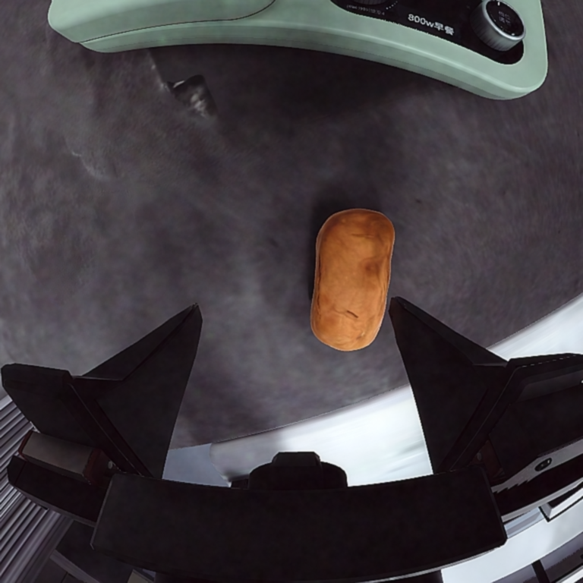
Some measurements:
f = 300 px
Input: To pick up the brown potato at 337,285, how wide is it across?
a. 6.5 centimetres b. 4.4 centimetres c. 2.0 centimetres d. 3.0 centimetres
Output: b.
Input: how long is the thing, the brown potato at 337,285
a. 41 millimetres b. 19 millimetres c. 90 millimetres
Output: c.
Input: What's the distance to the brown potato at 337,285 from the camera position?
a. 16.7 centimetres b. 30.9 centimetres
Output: a.
